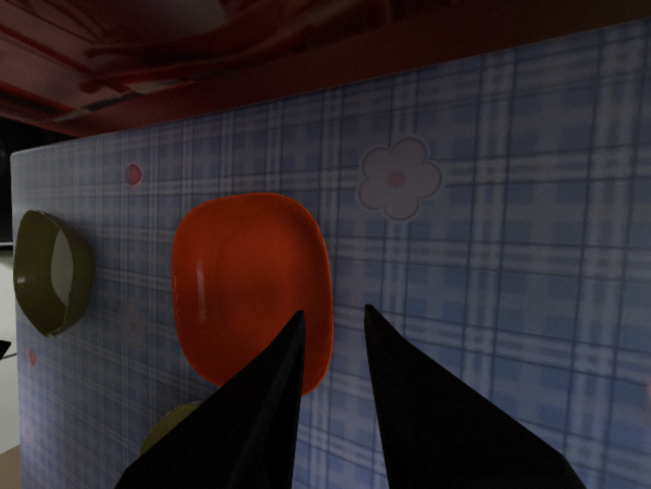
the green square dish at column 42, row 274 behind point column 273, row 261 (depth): 15.0 cm
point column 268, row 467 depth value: 7.7 cm
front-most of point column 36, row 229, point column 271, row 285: point column 271, row 285
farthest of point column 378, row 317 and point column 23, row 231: point column 23, row 231
